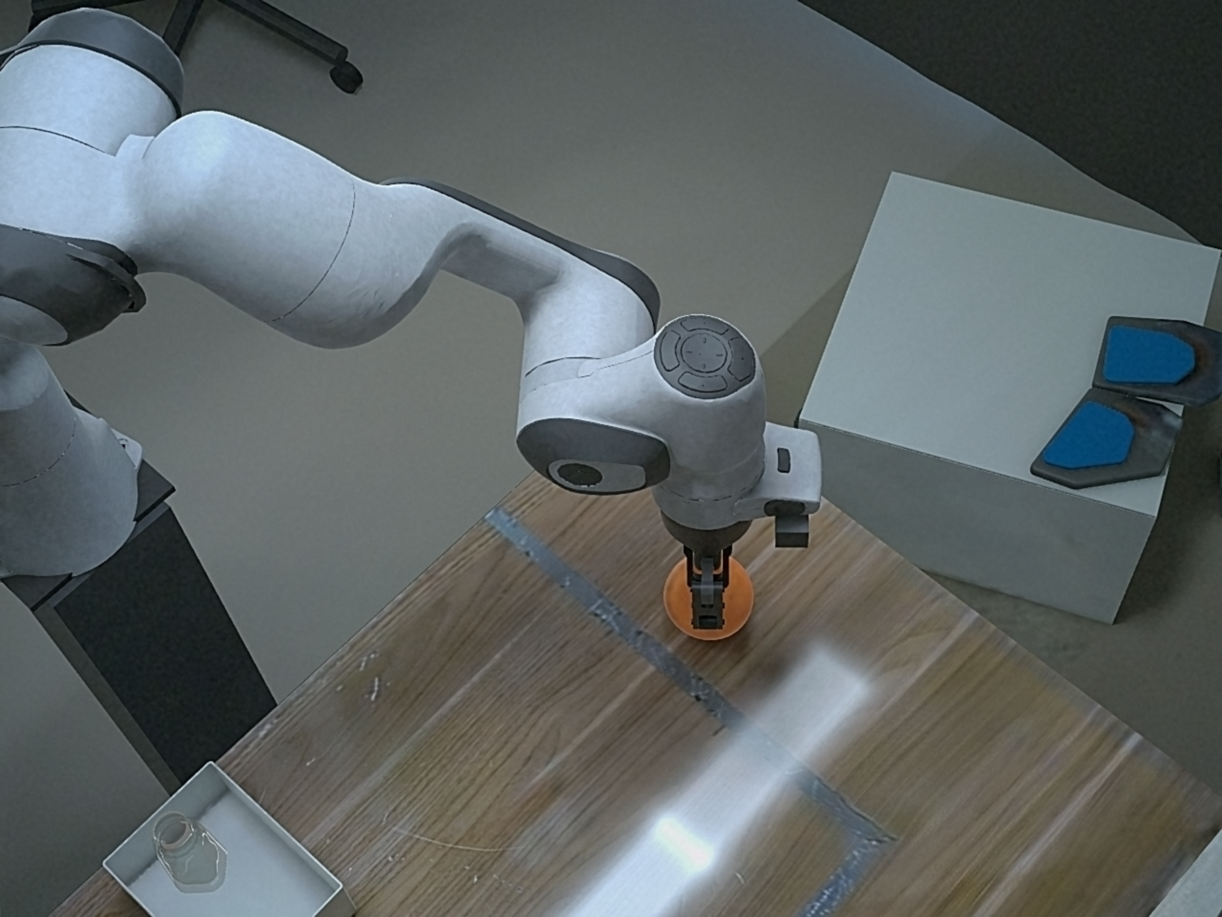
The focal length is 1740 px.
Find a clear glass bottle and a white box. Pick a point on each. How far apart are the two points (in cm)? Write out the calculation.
Clear glass bottle: at (173, 840), depth ≈ 141.8 cm
White box: at (1052, 458), depth ≈ 222.5 cm
Offset in the image plane ≈ 97.3 cm
Depth offset = 222.5 − 141.8 = 80.7 cm
Distance = √(offset in the image plane² + depth offset²) = √(97.3² + 80.7²) = 126.4 cm
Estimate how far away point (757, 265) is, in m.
2.835
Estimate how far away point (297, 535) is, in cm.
261.6
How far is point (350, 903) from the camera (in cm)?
139.8
